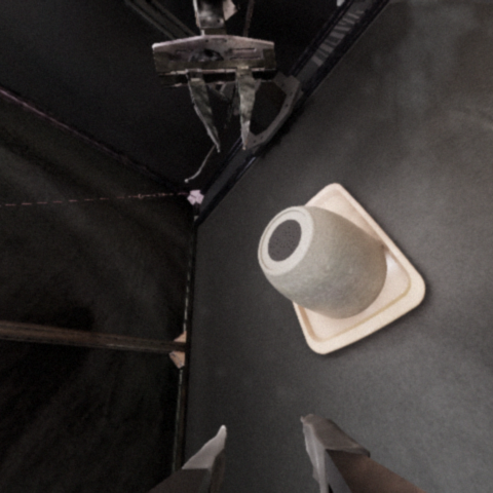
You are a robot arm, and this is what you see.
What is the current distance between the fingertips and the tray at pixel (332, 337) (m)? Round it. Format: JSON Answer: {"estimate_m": 0.18}
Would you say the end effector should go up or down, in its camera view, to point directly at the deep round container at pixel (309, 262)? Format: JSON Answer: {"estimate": "up"}
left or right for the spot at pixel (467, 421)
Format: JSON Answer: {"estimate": "right"}
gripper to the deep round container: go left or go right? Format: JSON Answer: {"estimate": "right"}
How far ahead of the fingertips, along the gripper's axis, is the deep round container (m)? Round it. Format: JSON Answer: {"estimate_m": 0.10}
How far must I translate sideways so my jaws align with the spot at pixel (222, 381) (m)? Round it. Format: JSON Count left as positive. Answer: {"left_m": 0.07}
